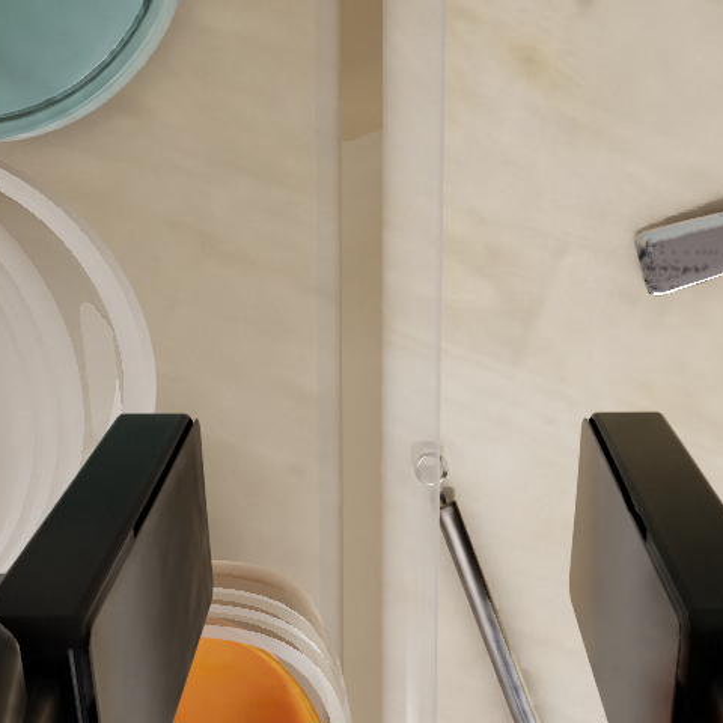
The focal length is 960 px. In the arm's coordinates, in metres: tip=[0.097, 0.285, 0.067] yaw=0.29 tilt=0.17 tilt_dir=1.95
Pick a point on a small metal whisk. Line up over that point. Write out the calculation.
Small metal whisk: at (451, 527)
Going straight down, the gripper lands at: (394, 426)
Gap right in the image ≈ 0.014 m
Gap up in the image ≈ -0.051 m
Image right, in the arm's axes = (cos(yaw), sin(yaw)) = (cos(0.29), sin(0.29)) = (0.958, 0.286)
Image up, in the arm's axes = (-sin(yaw), cos(yaw)) = (-0.286, 0.958)
Move = gap right * image right + gap up * image up = 0.014 * (0.958, 0.286) + (-0.051) * (-0.286, 0.958) = (0.028, -0.045) m
New position = tip + move = (0.097, 0.285) + (0.028, -0.045) = (0.125, 0.240) m
Distance to move = sqrt(0.028^2 + (-0.045)^2) = 0.053 m
Lined up to begin with (within 0.02 m)? 0.053 >= 0.02, so no
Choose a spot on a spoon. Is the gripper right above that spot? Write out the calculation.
Spoon: at (672, 252)
Going straight down, the gripper lands at: (394, 426)
Gap right in the image ≈ 0.068 m
Gap up in the image ≈ 0.019 m
Image right, in the arm's axes = (cos(yaw), sin(yaw)) = (cos(0.29), sin(0.29)) = (0.958, 0.286)
Image up, in the arm's axes = (-sin(yaw), cos(yaw)) = (-0.286, 0.958)
Move = gap right * image right + gap up * image up = 0.068 * (0.958, 0.286) + 0.019 * (-0.286, 0.958) = (0.060, 0.038) m
New position = tip + move = (0.097, 0.285) + (0.060, 0.038) = (0.157, 0.323) m
Distance to move = sqrt(0.060^2 + 0.038^2) = 0.071 m
Lined up (within 0.02 m)? 0.071 >= 0.02, so no
